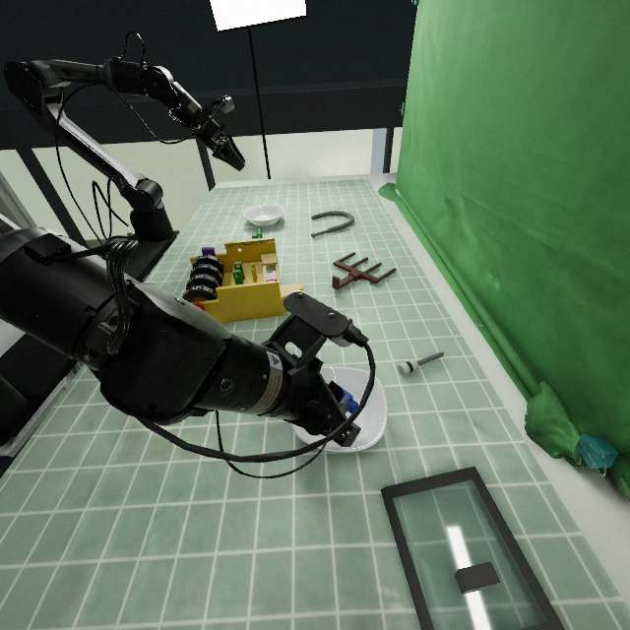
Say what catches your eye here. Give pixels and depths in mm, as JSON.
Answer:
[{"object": "cover", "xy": [428, 514], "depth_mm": 315}, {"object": "white square bowl", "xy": [264, 218], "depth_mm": 966}, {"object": "brown forked bar", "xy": [336, 282], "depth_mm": 626}, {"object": "shackle", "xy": [350, 221], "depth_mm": 891}]

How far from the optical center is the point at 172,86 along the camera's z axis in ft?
2.16

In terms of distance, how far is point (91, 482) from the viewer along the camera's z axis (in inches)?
14.34

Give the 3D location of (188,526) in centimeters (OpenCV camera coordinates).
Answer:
(-13.7, 22.8, 32.5)

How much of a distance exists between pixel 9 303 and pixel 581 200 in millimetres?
523

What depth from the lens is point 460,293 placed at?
61.6 centimetres

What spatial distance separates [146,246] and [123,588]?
0.77m

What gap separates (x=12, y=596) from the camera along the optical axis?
11.31 inches

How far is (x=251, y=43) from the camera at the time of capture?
1.36 meters

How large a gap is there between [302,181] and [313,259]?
0.67 metres

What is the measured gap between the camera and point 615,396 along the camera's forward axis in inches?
12.75

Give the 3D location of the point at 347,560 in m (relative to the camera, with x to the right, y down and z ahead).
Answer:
(0.032, 0.242, 0.295)

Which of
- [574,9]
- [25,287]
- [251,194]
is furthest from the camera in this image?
[251,194]

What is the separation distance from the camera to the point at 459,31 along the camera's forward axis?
606mm

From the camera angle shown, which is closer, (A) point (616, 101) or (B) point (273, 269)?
(A) point (616, 101)

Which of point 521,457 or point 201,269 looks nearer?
point 521,457

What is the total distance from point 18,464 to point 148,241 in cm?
63.4

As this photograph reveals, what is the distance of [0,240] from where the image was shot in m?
0.15
